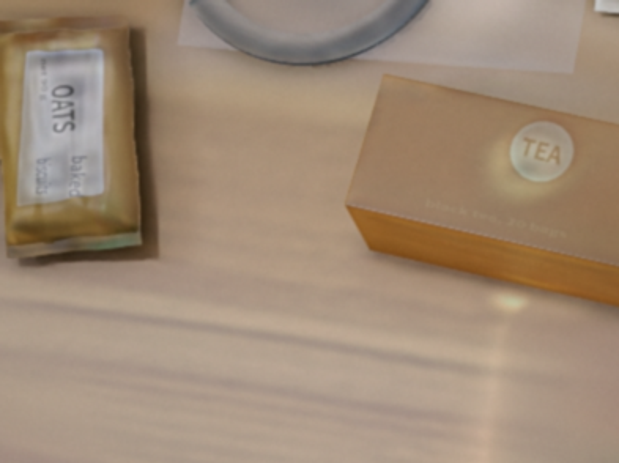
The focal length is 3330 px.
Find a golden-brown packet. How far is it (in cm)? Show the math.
Position in the image: (57, 131)
Edges: (61, 17), (73, 250)
Apparent size = √((73 - 61)² + (250 - 17)²) = 233 px
Physical size ≈ 12.5 cm
Depth = focal length · physical size / apparent size = 3330 · 12.5 / 233 = 178.6 cm
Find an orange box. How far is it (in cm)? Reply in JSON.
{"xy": [490, 207], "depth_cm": 159.9}
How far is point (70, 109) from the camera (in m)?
1.688
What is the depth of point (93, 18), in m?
1.714
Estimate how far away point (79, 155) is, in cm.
168.0
